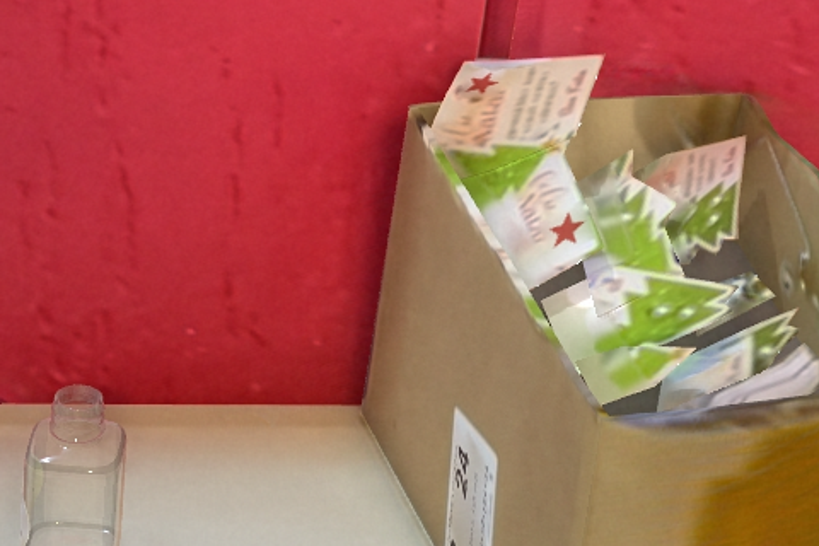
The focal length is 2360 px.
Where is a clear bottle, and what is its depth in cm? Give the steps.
Pixel: (62, 507)
Edge pixels: (22, 479), (124, 485)
Size in the image = √((124 − 22)² + (485 − 479)²) = 102 px
Actual size ≈ 3.0 cm
Depth = focal length × actual size / size in the image = 2360 × 3.0 / 102 = 69.4 cm
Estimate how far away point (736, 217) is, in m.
0.76
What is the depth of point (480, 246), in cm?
72.2
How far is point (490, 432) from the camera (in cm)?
71.9
